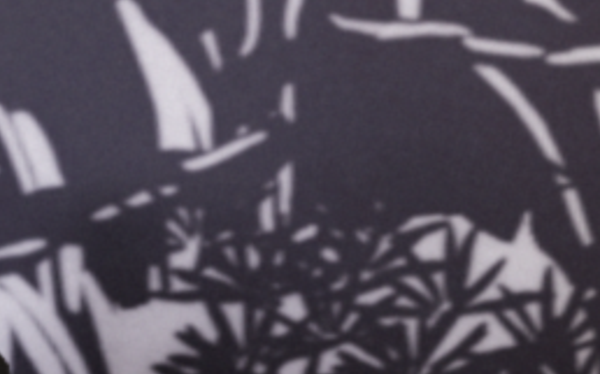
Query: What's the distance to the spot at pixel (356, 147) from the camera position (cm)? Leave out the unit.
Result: 12.9
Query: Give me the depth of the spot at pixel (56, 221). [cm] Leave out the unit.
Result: 13.2
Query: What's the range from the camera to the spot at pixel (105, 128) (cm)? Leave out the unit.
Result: 13.0
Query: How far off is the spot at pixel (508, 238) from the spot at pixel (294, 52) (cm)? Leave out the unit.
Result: 2.8
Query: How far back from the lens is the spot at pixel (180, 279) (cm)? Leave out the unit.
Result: 13.3
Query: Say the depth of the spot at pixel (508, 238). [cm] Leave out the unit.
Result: 13.0
